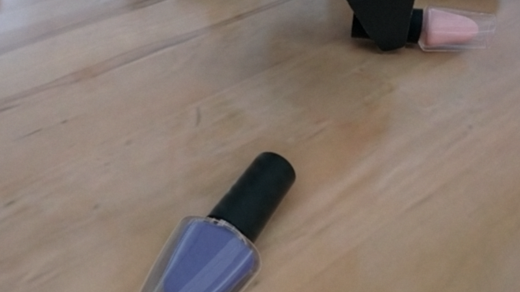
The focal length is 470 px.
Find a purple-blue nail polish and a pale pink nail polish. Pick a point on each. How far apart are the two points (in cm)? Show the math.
Purple-blue nail polish: at (205, 268), depth ≈ 11.8 cm
Pale pink nail polish: at (458, 25), depth ≈ 20.4 cm
Offset in the image plane ≈ 13.3 cm
Depth offset = 20.4 - 11.8 = 8.6 cm
Distance = √(offset in the image plane² + depth offset²) = √(13.3² + 8.6²) = 15.8 cm
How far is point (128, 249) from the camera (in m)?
0.145
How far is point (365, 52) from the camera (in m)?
0.221
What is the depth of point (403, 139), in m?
0.176
